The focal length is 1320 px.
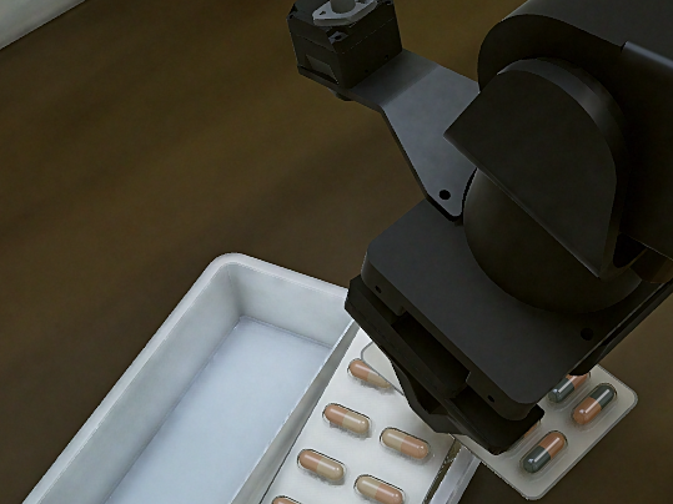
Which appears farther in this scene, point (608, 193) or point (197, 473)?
point (197, 473)

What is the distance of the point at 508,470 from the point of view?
1.479 ft

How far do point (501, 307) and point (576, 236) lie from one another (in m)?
0.06

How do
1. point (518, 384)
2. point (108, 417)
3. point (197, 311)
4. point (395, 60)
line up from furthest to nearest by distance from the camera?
point (197, 311) → point (108, 417) → point (395, 60) → point (518, 384)

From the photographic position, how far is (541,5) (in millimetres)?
295

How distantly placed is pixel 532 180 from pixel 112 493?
28.1 centimetres

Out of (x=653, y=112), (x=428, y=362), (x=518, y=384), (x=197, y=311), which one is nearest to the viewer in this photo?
(x=653, y=112)

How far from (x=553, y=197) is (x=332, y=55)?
0.367 feet

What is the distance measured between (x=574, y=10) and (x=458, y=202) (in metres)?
0.10

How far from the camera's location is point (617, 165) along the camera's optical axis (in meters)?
0.29

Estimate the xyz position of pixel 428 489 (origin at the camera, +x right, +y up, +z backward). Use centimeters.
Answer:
(3.5, -8.9, -49.4)

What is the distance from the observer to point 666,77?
0.27 meters

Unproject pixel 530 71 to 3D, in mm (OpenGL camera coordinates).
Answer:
(43, 40, -291)

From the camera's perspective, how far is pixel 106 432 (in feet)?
1.71

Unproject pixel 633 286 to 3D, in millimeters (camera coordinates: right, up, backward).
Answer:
(84, -10, -373)

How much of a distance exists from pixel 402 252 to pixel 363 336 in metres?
0.16

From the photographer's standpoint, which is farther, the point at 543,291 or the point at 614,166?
the point at 543,291

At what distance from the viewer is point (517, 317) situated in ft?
1.22

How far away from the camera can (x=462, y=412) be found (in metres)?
0.39

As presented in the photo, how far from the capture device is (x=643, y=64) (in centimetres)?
27.5

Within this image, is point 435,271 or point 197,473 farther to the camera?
point 197,473

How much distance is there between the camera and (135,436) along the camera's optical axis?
1.768 feet

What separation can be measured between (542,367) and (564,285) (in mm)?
24
